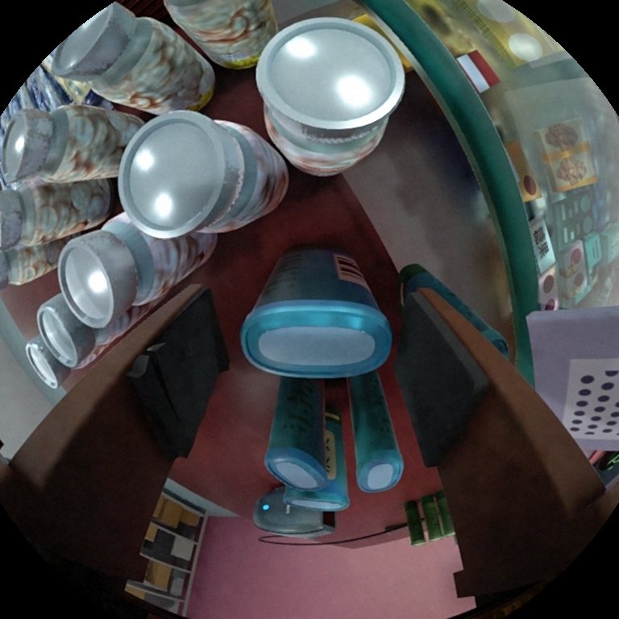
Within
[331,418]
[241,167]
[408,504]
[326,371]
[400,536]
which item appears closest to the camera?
[241,167]

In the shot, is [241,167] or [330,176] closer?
[241,167]

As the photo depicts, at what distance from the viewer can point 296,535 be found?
0.190 metres

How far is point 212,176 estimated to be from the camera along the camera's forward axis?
0.043 meters

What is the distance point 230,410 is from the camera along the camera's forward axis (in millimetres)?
190

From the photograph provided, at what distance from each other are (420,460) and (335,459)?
6.17 inches

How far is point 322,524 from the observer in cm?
18.9

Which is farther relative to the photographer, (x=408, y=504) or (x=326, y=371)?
(x=408, y=504)

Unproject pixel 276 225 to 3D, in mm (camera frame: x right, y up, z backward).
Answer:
(-17, 43, -124)

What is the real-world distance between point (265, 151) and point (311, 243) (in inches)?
2.72

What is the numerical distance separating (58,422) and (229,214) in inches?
2.35

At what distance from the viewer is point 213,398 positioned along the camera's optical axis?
18.4 centimetres

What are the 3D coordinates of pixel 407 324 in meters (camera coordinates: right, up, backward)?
(0.025, -0.004, -0.062)

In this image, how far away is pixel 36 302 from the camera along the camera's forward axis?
150 millimetres

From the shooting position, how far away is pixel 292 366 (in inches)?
2.66

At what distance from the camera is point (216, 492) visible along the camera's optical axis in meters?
0.286

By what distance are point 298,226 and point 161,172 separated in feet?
0.290

